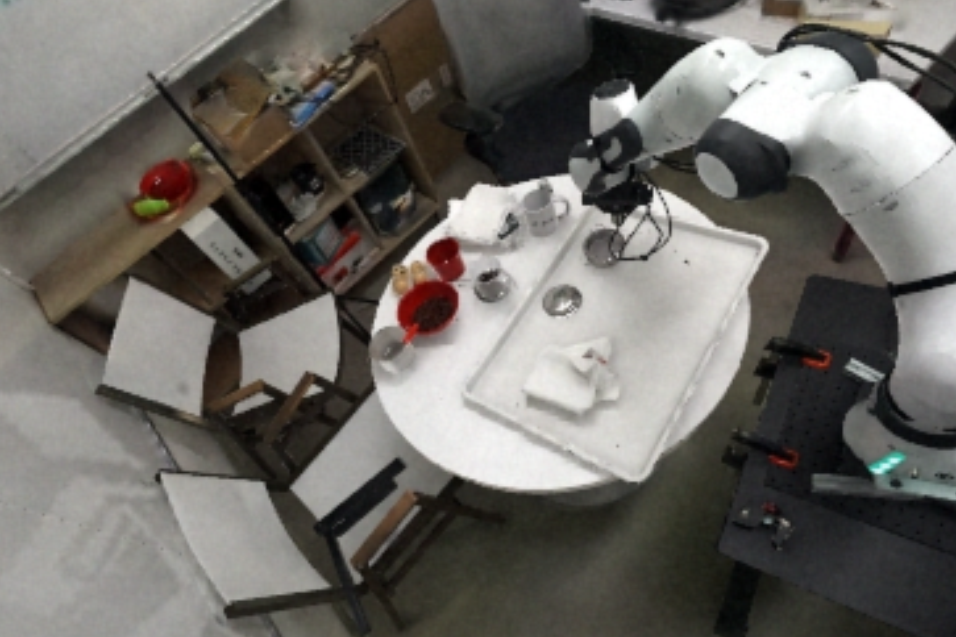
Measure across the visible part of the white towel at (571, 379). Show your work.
Real size ≈ 19.6 cm
Opposite edges: (521, 387), (613, 373)
Apparent size = √((613 - 521)² + (387 - 373)²) = 93 px
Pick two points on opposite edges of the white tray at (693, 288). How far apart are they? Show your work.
Real size ≈ 44.7 cm
Opposite edges: (537, 277), (705, 366)
Apparent size = √((705 - 537)² + (366 - 277)²) = 190 px
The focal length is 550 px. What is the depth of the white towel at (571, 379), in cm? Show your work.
Depth = focal length × real size / apparent size = 550 × 19.6 / 93 = 115.9 cm
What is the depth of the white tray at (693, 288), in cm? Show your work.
Depth = focal length × real size / apparent size = 550 × 44.7 / 190 = 129.4 cm
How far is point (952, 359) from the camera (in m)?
0.543
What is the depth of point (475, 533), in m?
1.826
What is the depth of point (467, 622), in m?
1.692
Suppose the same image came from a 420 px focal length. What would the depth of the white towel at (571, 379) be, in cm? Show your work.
Depth = focal length × real size / apparent size = 420 × 19.6 / 93 = 88.5 cm
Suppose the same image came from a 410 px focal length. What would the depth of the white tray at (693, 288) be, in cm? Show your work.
Depth = focal length × real size / apparent size = 410 × 44.7 / 190 = 96.5 cm
